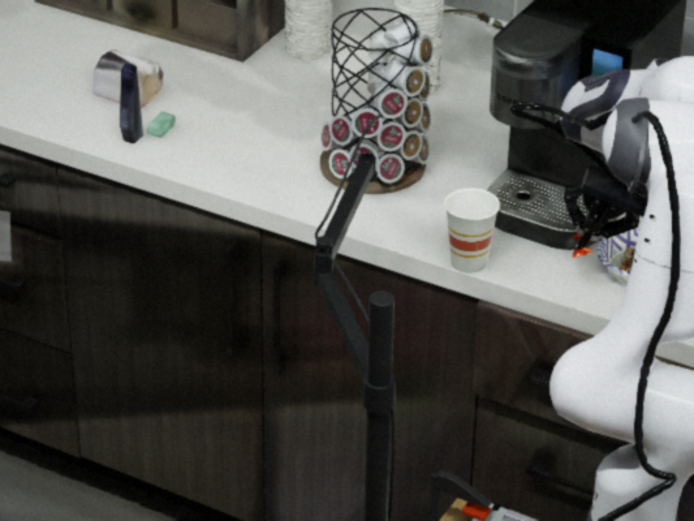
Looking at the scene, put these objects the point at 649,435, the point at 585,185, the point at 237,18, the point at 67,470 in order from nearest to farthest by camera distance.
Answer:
the point at 649,435 → the point at 585,185 → the point at 237,18 → the point at 67,470

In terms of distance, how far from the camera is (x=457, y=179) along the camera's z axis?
3.48 metres

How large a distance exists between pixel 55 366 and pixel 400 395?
76.7cm

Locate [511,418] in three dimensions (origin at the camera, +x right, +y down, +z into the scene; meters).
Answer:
(0.272, 0.262, 3.386)

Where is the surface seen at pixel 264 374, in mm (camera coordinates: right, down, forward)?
(-145, 202, 3620)

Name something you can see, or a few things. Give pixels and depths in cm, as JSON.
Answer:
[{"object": "cabinet door", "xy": [195, 361], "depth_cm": 369.2}, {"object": "paper cup", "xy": [474, 229], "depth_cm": 319.9}, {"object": "coffee pod holder", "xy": [337, 129], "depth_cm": 339.3}]

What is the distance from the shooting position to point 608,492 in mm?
2623

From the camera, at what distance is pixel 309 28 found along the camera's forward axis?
3768 millimetres

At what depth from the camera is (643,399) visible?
2505 mm

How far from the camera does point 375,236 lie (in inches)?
131.49

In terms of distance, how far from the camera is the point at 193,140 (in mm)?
3575

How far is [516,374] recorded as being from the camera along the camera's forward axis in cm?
330.0

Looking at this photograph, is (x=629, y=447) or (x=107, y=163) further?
(x=107, y=163)

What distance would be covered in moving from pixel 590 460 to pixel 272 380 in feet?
1.99

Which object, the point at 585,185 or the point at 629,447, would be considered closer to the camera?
the point at 629,447

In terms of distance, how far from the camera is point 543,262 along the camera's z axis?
3.29m

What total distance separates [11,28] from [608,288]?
4.390 ft

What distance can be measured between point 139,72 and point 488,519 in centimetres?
116.1
